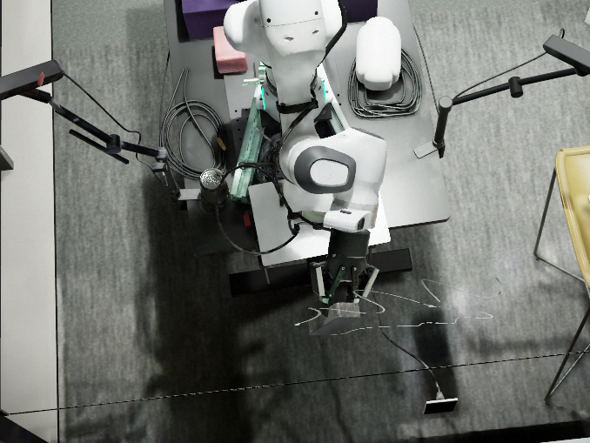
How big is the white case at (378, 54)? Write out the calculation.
True size ~ 17.3 cm
Edges: (378, 16), (378, 90)
Size in pixels = 90 - 16 = 74 px
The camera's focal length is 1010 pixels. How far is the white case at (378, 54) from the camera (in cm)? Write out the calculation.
Depth = focal length * true size / size in pixels = 1010 * 17.3 / 74 = 236.1 cm
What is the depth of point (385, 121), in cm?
247.6
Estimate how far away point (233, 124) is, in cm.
246.0
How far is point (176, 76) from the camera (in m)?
2.511
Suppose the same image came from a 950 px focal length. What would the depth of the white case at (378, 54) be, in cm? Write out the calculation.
Depth = focal length * true size / size in pixels = 950 * 17.3 / 74 = 222.1 cm
